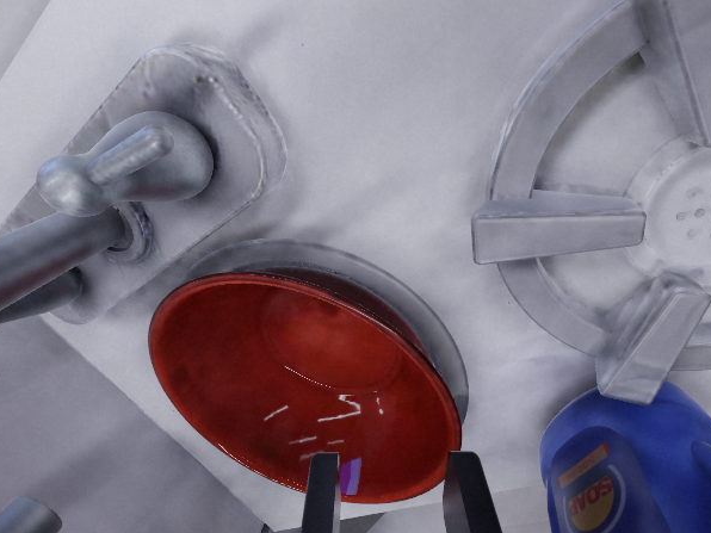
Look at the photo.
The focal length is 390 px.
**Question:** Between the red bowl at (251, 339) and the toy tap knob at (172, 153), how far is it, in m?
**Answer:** 0.145 m

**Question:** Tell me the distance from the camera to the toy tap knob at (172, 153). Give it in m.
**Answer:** 0.119 m

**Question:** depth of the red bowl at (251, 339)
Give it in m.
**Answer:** 0.240 m

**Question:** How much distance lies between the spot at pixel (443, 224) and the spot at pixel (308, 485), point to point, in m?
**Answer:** 0.101 m

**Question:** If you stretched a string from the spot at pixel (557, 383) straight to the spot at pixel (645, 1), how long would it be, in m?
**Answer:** 0.141 m

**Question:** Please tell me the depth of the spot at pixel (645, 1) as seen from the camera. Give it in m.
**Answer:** 0.092 m

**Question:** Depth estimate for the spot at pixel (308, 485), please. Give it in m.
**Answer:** 0.082 m

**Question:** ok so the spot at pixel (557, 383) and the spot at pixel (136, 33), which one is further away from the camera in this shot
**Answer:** The spot at pixel (557, 383)

